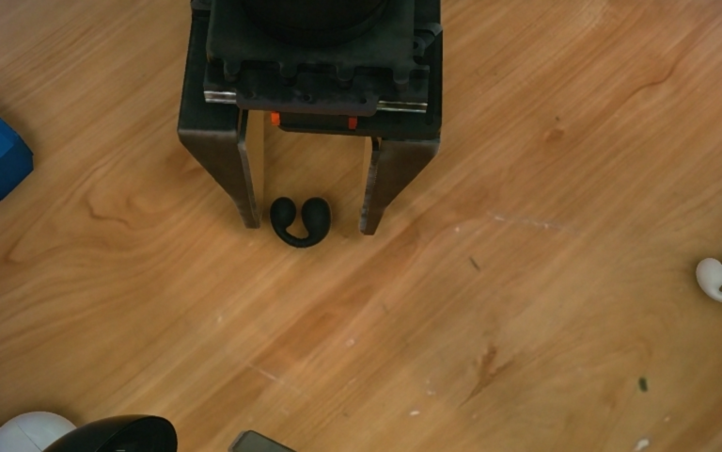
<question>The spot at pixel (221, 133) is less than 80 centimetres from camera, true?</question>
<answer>Yes.</answer>
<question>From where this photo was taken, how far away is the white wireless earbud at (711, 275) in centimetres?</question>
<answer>45.1</answer>
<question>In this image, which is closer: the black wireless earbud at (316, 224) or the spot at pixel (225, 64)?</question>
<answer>spot at pixel (225, 64)</answer>
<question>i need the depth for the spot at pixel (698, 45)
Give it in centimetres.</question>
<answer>49.4</answer>
